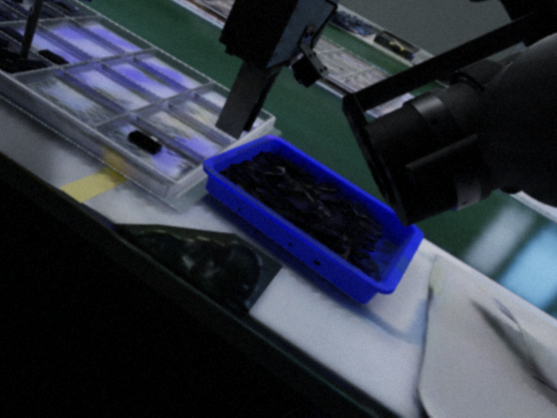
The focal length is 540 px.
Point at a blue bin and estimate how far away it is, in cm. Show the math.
Pixel: (303, 224)
Edges: (220, 153), (403, 273)
Size in the image = sqrt((403 - 220)^2 + (273 - 153)^2) = 219 px
True size ≈ 22.0 cm
Distance from the camera = focal length * true size / size in the image = 540 * 22.0 / 219 = 54.2 cm
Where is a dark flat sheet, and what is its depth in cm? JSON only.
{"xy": [194, 254], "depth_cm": 45.5}
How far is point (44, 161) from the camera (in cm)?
47.9
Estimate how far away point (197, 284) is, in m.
0.43
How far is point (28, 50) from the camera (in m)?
0.57
